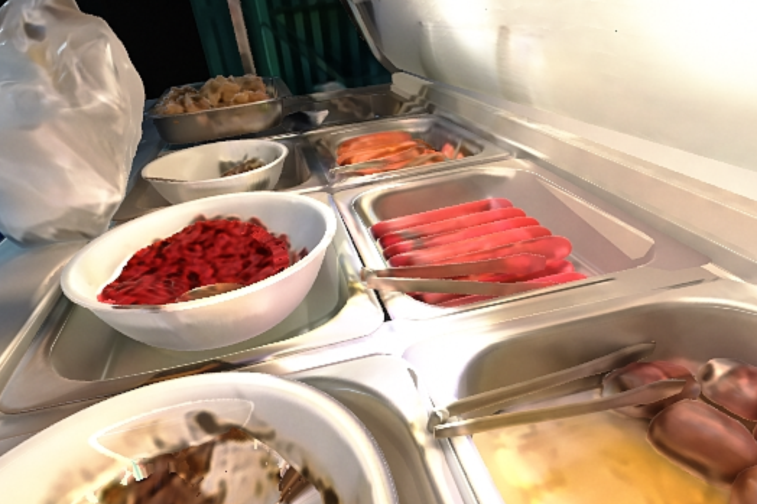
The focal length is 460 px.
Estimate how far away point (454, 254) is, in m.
0.461
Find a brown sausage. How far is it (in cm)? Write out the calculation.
Pixel: (711, 432)
Endpoints: (689, 471), (722, 413)
Apparent size = √((722 - 689)² + (471 - 413)²) = 67 px
Physical size ≈ 4.1 cm
Distance = focal length · physical size / apparent size = 460 · 4.1 / 67 = 28.1 cm
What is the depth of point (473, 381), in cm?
30.2
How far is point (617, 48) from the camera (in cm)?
32.6
